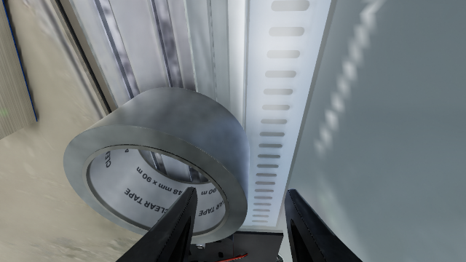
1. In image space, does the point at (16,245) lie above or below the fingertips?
below
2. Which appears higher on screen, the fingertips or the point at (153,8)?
the point at (153,8)
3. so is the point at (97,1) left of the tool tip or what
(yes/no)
yes
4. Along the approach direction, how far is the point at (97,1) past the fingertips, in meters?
0.047
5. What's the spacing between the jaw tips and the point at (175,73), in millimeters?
84
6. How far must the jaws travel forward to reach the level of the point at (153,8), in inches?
1.8
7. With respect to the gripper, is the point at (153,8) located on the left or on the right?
left
